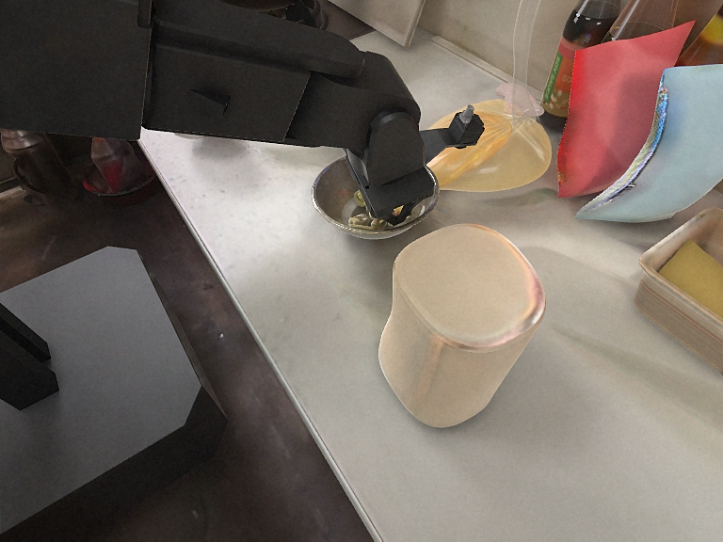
Of the beige column @ (417, 361) and the spot at (333, 0), the one in front from the camera's view is the beige column @ (417, 361).
The spot at (265, 66) lies at roughly 294 mm from the camera.
In this image, the depth of the spot at (68, 321) is roughly 1098 mm.
The depth of the spot at (134, 85) is 257 mm.
The distance from the spot at (129, 486) to the spot at (134, 85) is 972 mm.
